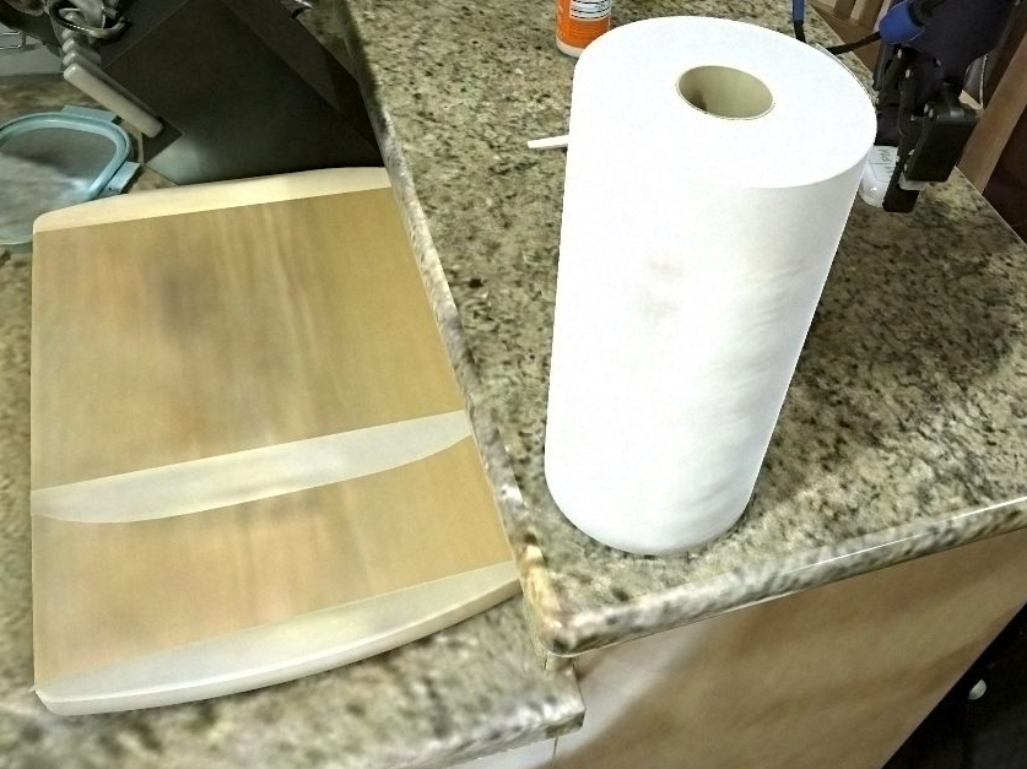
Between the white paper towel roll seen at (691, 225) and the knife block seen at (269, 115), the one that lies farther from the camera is the knife block.
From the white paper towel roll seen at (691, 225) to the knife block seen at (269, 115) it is 612 millimetres.
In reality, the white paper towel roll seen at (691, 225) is 127 millimetres wide.
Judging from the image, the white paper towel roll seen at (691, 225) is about 297 millimetres long.
